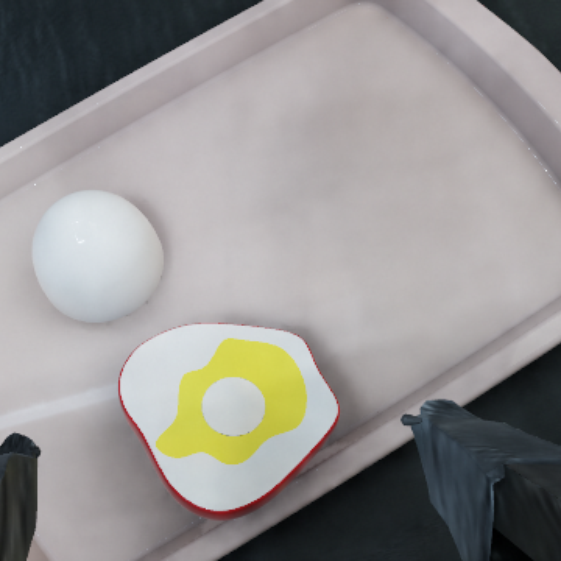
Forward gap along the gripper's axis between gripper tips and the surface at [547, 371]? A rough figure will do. Approx. 10 cm.
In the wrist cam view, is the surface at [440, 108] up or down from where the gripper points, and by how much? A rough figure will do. Up: 1 cm.
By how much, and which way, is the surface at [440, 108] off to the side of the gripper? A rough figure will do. Right: 8 cm.
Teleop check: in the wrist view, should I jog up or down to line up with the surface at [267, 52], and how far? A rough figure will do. Up: 2 cm.
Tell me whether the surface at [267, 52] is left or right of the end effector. Right.
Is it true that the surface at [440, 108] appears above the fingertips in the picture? Yes.
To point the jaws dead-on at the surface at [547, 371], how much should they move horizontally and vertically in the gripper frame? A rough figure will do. Right: 9 cm / down: 5 cm.
